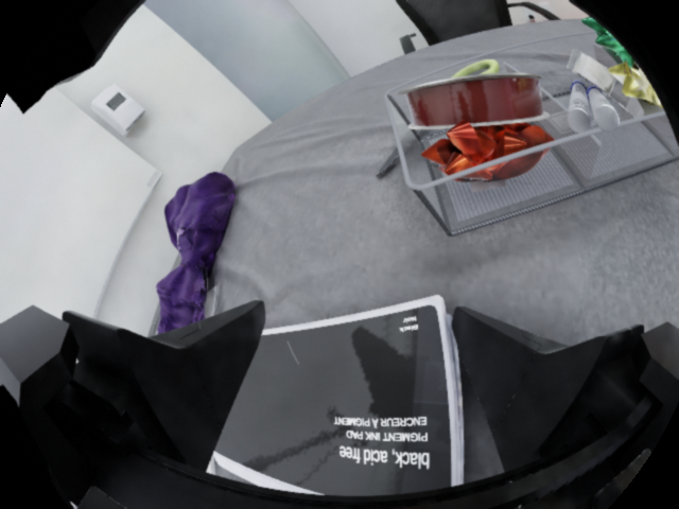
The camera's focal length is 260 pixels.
### what depth is the purple umbrella seen at (207, 206) at
(Unit: millimetres)
Approx. 353mm

### Camera distance of the marker seen at (579, 115) in millimetres?
Approx. 66mm

### Please tell me the depth of the red ribbon spool seen at (437, 101) as seen from the camera. (Unit: millimetres)
Approx. 112mm

### Could you estimate how far the spot at pixel (245, 146) is from the camera in millimetres?
Approx. 579mm

### Estimate the camera's range to the spot at pixel (470, 299). (Unit: millimetres)
Approx. 130mm

